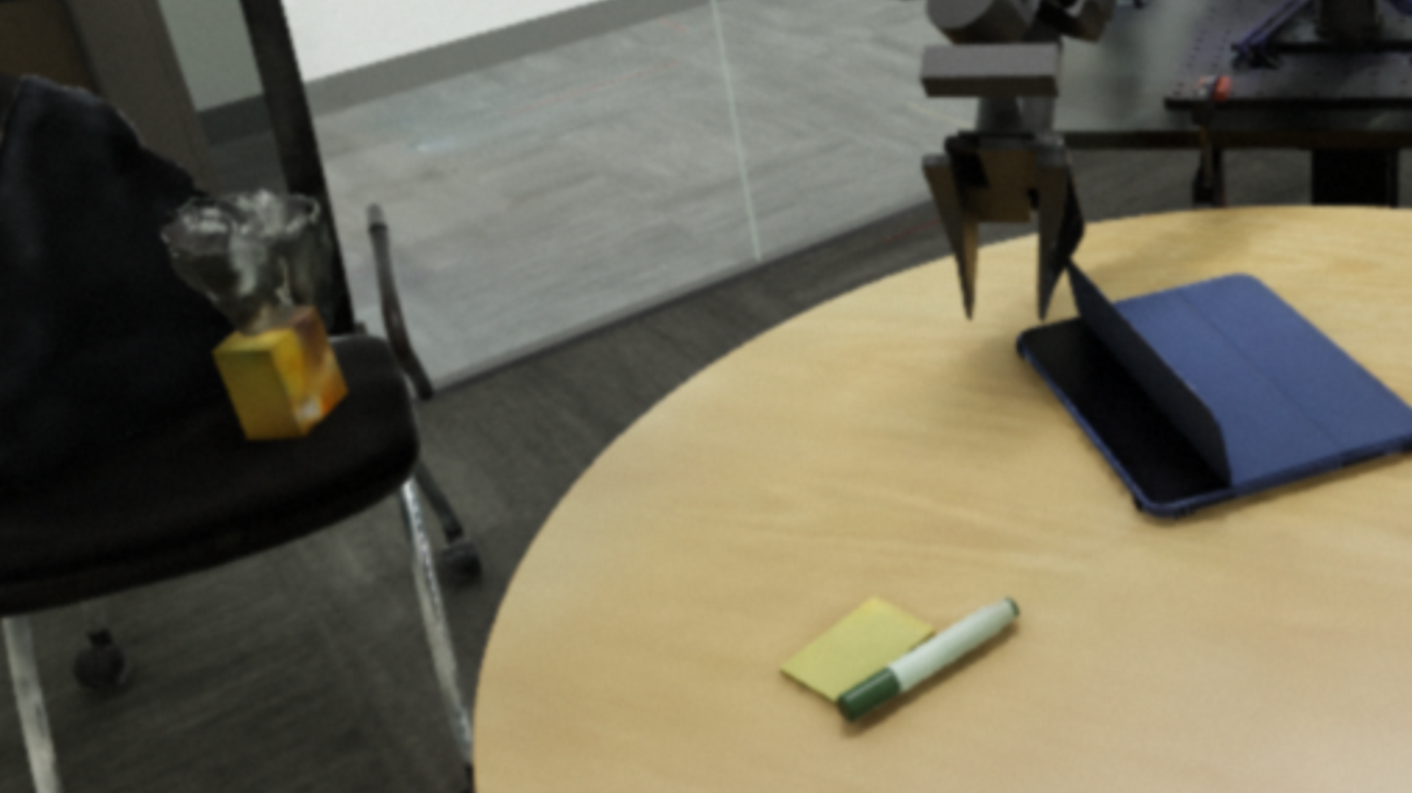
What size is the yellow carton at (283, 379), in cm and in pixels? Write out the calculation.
Actual size ≈ 11.9 cm
Edge pixels: (264, 331), (306, 434)
Size in the image = sqrt((306 - 264)^2 + (434 - 331)^2) = 111 px
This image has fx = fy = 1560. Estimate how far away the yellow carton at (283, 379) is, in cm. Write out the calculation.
Distance = focal length * actual size / size in the image = 1560 * 11.9 / 111 = 167.2 cm
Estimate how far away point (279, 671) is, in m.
2.067
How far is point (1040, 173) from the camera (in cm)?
104.2
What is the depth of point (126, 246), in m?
1.700
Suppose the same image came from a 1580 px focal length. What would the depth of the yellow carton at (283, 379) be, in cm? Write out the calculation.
Distance = focal length * actual size / size in the image = 1580 * 11.9 / 111 = 169.4 cm
